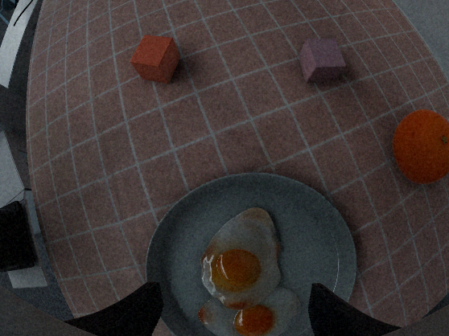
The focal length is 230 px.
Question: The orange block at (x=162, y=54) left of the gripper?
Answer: yep

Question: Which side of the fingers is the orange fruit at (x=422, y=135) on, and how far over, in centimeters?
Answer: 16.7 cm to the right

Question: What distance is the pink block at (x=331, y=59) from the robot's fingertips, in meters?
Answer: around 0.208 m

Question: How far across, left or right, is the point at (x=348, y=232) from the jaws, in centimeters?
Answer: 9.5 cm to the right

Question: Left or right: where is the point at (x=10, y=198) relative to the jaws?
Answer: left

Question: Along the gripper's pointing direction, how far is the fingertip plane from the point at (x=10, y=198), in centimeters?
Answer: around 7.6 cm

